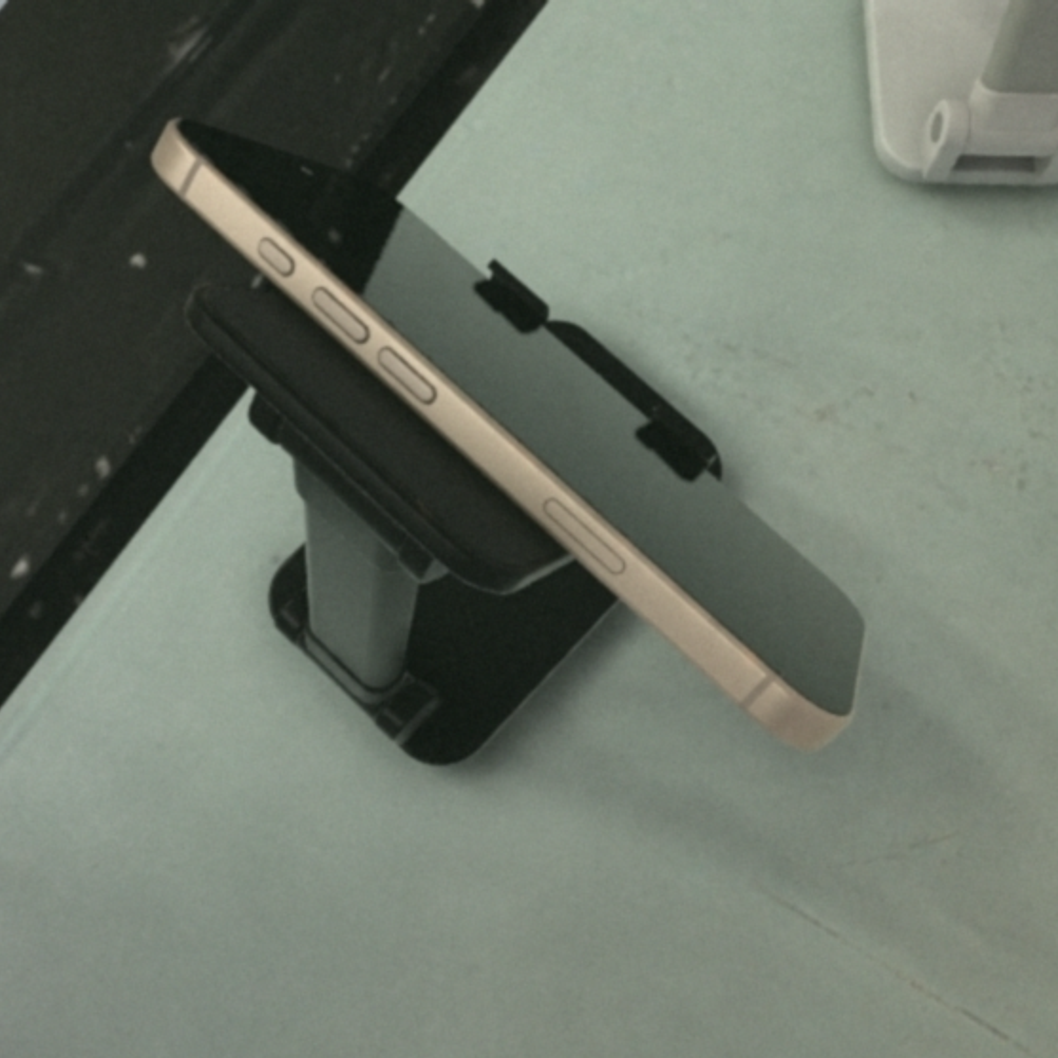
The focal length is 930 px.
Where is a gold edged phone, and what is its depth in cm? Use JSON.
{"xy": [392, 320], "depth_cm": 14.4}
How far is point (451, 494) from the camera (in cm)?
13.2
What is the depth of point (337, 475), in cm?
14.1
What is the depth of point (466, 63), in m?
0.284
